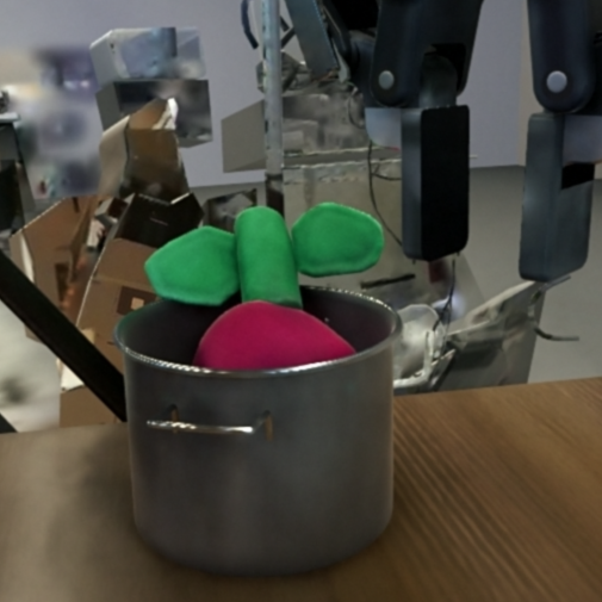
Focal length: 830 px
Input: In this picture, how far from the camera is the pink toy located at [260, 236] (m)?
Output: 0.304m
Input: Depth to the metal pot located at [222, 476], please. (in m)
Output: 0.242m
Input: what is distance between the pink toy located at [260, 236] and pixel [506, 434]
(in m)
Output: 0.131m
Input: How much distance lies between the metal pot located at [222, 476] and pixel [304, 224], point to point (m)?
Output: 0.107m
Input: Which one is more in the foreground, pixel [304, 224] or pixel [131, 289]?
Output: pixel [304, 224]
